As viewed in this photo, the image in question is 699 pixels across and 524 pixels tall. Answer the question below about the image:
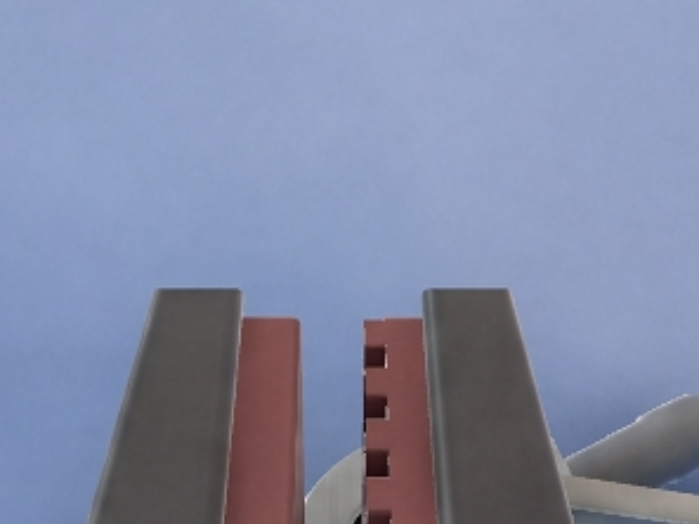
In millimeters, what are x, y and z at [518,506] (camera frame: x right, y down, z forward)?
(7, 10, 69)

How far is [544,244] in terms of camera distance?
0.485ft

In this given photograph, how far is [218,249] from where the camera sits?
14.8cm

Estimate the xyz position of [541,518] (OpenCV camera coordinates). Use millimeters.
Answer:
(8, 11, 68)

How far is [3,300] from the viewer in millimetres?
144

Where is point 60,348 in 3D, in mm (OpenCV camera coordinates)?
(-25, 8, 140)

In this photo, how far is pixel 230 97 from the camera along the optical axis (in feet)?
0.54

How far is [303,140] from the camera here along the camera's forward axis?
159 millimetres

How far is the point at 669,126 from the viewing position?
6.27 inches

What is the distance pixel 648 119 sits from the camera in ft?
0.53

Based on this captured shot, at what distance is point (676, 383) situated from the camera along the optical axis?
13.6cm

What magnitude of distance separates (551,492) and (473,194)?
85 millimetres

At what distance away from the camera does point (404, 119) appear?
161mm
